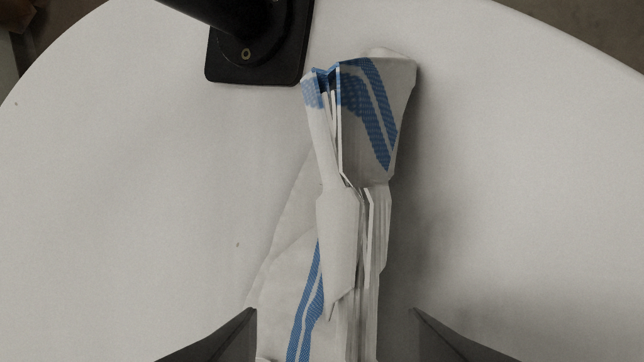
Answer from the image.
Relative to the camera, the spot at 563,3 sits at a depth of 0.804 m.
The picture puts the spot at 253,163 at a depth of 0.266 m.
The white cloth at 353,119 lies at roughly 0.151 m from the camera.
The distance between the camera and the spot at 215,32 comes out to 0.279 m.
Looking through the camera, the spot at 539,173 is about 0.182 m away.
